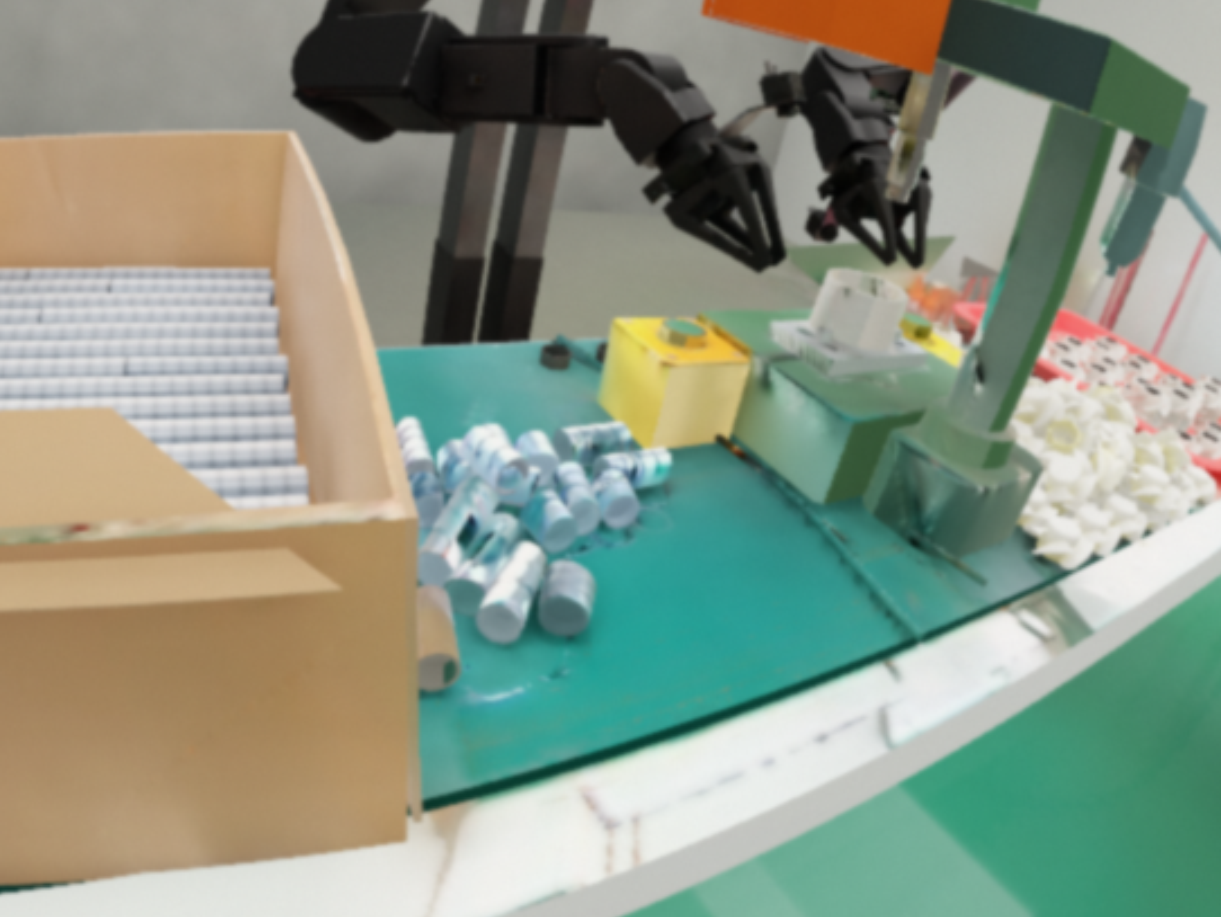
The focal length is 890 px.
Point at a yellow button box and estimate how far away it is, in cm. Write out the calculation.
Pixel: (667, 406)
Edge pixels: (599, 383), (745, 383)
Apparent size = 745 - 599 = 146 px
Physical size ≈ 9.3 cm
Depth = focal length * physical size / apparent size = 890 * 9.3 / 146 = 56.7 cm
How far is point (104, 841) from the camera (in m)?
0.198
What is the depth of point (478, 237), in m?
1.216
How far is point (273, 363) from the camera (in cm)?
42.3
